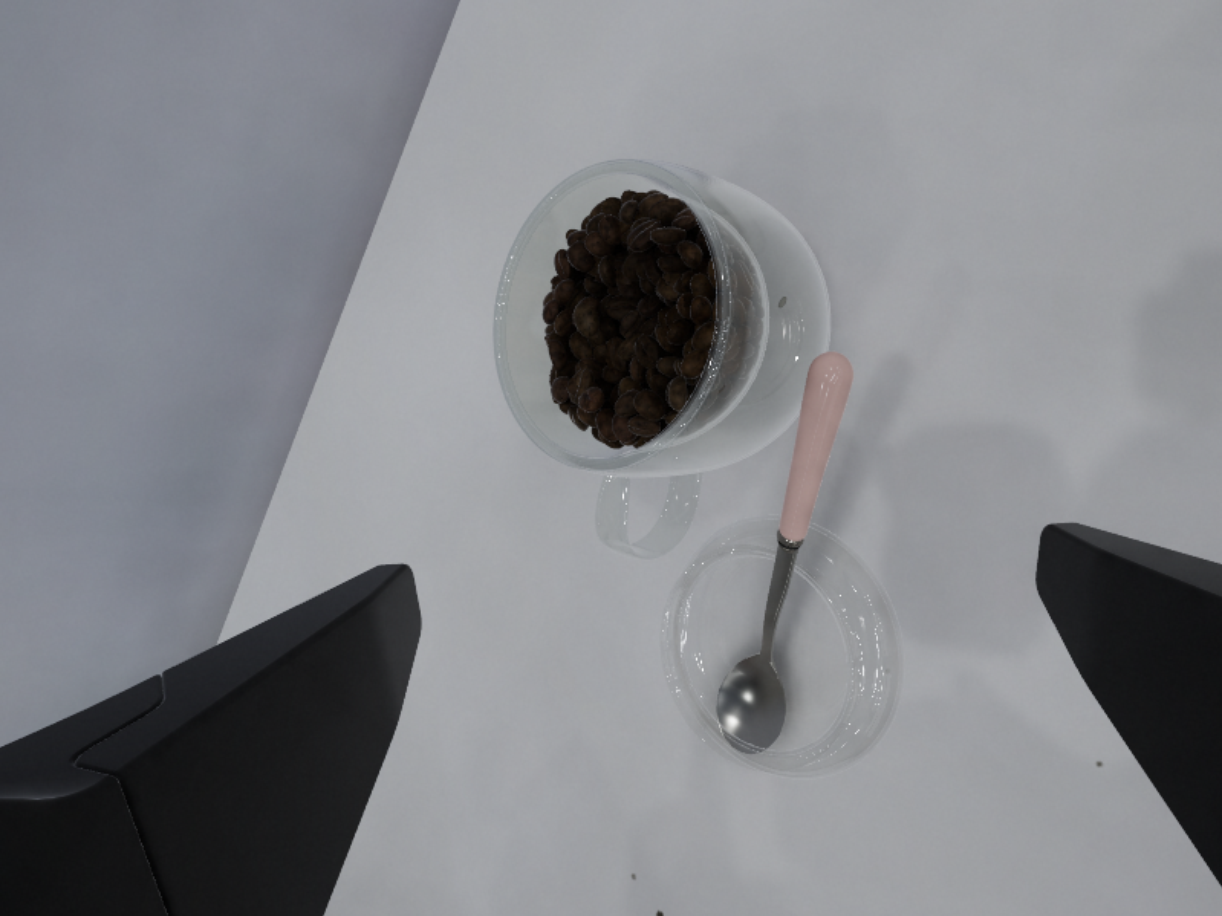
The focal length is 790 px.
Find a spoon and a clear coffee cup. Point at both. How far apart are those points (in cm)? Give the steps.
Spoon: at (757, 701), depth ≈ 28.4 cm
Clear coffee cup: at (733, 418), depth ≈ 21.6 cm
Difference across the image ≈ 10.0 cm
Depth difference = 28.4 − 21.6 = 6.8 cm
Distance = √(difference across the image² + depth difference²) = √(10.0² + 6.8²) = 12.1 cm
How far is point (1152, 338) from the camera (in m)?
0.21
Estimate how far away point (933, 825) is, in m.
0.25
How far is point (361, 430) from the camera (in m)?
0.43
